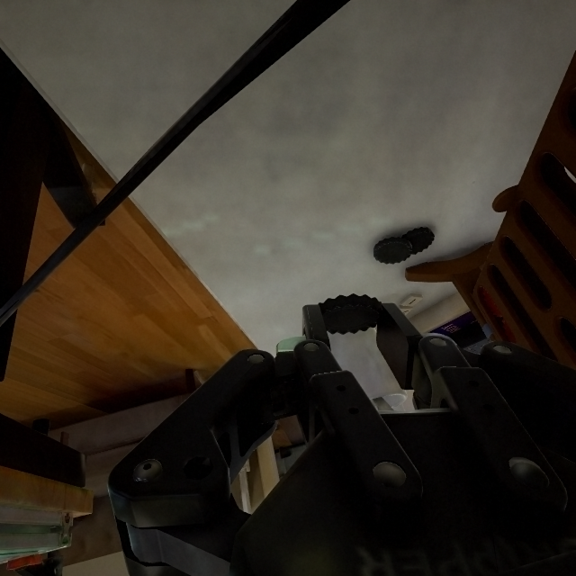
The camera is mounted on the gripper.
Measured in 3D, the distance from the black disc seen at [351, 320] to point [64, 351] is 169.7 centimeters.
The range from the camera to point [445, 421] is 9.0 centimeters.
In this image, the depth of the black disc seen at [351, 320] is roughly 17.0 centimeters.
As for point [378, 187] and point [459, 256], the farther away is point [459, 256].
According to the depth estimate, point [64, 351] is 153.9 centimeters from the camera.
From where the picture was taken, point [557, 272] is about 20.7 centimeters away.
